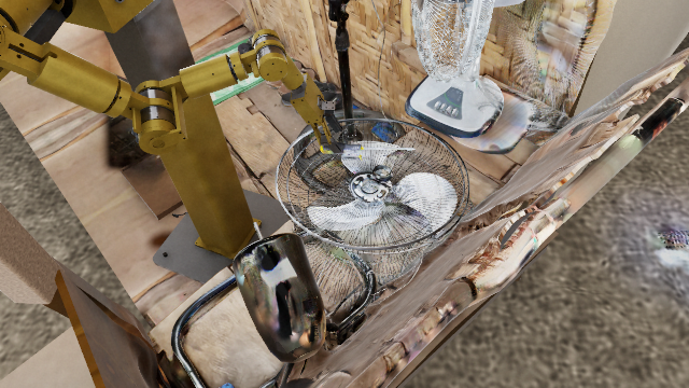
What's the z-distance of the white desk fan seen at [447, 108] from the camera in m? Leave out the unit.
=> 1.58
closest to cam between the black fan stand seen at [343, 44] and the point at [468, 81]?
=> point at [468, 81]
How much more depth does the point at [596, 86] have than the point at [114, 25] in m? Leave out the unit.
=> 0.58
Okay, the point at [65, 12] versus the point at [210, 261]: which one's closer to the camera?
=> point at [65, 12]
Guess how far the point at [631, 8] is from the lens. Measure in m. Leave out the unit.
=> 1.51
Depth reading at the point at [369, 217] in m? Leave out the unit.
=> 1.29
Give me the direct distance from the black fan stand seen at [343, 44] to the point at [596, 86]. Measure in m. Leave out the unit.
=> 0.87
